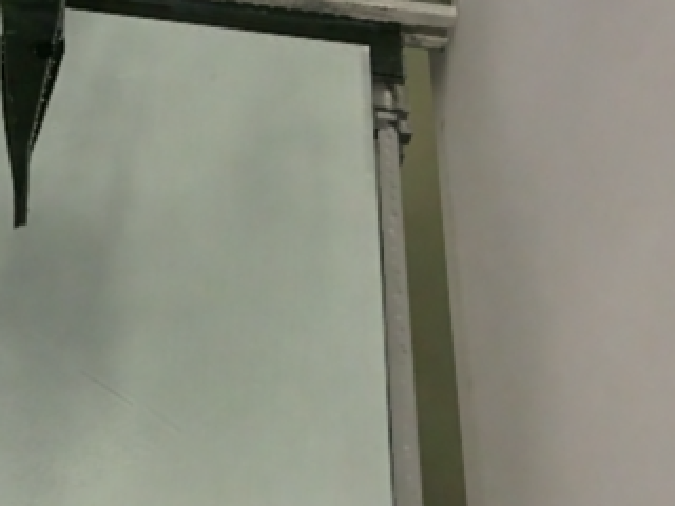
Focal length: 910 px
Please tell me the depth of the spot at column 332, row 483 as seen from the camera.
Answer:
34.5 cm
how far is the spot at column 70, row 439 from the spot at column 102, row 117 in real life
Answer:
17.4 cm
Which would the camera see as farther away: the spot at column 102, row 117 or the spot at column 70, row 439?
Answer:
The spot at column 102, row 117
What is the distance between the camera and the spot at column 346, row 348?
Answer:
38.3 cm
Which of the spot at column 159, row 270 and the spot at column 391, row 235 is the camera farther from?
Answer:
The spot at column 391, row 235
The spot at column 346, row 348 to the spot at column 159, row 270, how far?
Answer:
8.6 cm
